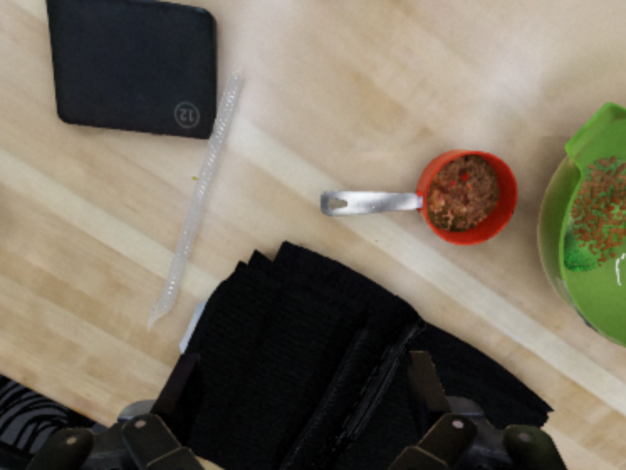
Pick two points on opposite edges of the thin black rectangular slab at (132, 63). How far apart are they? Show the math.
Real size ~ 12.1 cm
Opposite edges: (52, 54), (218, 73)
Size in pixels = sqrt((218 - 52)**2 + (73 - 54)**2) = 167 px
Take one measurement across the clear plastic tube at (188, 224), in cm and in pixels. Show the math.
Real size ~ 22.2 cm
Opposite edges: (158, 318), (241, 67)
Size in pixels = sqrt((241 - 158)**2 + (318 - 67)**2) = 264 px
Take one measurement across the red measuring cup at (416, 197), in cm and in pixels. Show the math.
Real size ~ 15.5 cm
Opposite edges: (320, 197), (516, 197)
Size in pixels = 516 - 320 = 196 px
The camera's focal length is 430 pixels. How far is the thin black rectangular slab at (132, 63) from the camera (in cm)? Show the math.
Depth = focal length * real size / size in pixels = 430 * 12.1 / 167 = 31.2 cm
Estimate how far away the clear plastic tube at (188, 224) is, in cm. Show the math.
Depth = focal length * real size / size in pixels = 430 * 22.2 / 264 = 36.2 cm
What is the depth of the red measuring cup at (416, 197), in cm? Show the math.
Depth = focal length * real size / size in pixels = 430 * 15.5 / 196 = 34.0 cm
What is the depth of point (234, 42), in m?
0.331
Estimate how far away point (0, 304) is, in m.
0.400
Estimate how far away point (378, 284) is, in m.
0.379
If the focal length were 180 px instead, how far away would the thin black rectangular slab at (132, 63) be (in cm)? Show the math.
Depth = focal length * real size / size in pixels = 180 * 12.1 / 167 = 13.0 cm
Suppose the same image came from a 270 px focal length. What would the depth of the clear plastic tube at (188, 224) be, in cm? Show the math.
Depth = focal length * real size / size in pixels = 270 * 22.2 / 264 = 22.7 cm
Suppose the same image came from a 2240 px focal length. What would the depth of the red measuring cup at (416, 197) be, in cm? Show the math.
Depth = focal length * real size / size in pixels = 2240 * 15.5 / 196 = 177.1 cm
